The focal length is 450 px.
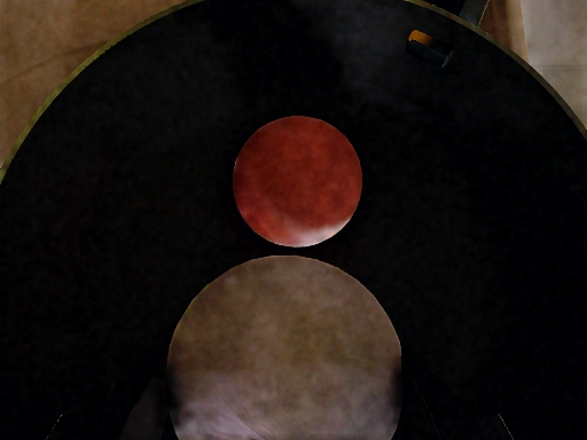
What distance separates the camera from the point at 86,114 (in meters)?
0.174

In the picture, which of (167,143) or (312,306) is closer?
(312,306)

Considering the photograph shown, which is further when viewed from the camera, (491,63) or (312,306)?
(491,63)

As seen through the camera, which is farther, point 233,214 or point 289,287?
point 233,214

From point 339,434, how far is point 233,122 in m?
0.146

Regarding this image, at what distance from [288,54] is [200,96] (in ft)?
0.137

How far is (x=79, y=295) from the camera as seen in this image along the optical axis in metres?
0.175

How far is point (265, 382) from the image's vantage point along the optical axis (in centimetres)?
8.2

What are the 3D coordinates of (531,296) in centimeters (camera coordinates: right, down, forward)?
(8.9, 2.9, 16.9)

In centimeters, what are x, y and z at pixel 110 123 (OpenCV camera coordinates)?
(-7.3, -3.9, 18.0)

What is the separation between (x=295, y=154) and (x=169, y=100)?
7.2 centimetres

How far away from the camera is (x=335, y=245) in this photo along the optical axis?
18.7 cm

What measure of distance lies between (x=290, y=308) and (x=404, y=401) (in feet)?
0.107

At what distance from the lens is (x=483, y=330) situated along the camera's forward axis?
17.4cm

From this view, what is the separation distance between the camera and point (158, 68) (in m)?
0.181

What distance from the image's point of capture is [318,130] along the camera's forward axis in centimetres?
15.5

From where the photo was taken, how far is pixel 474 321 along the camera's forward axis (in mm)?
175
